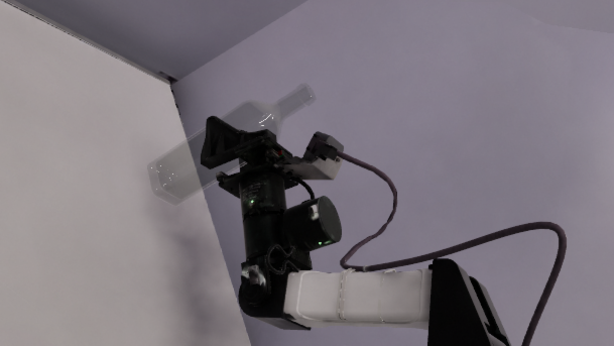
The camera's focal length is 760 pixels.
**what is distance of the point at <219, 276> to the camera
A: 1.119 meters
B: 0.117 meters
C: 0.248 meters
D: 0.527 meters**
A

**Please tell me whether the point at <157, 237> or the point at <270, 291> is farther from the camera.
A: the point at <270, 291>
B: the point at <157, 237>**
B

**How far is it from the point at <227, 272> over to the point at <177, 235>?
A: 0.225 meters
B: 0.115 meters
C: 0.441 meters**
B

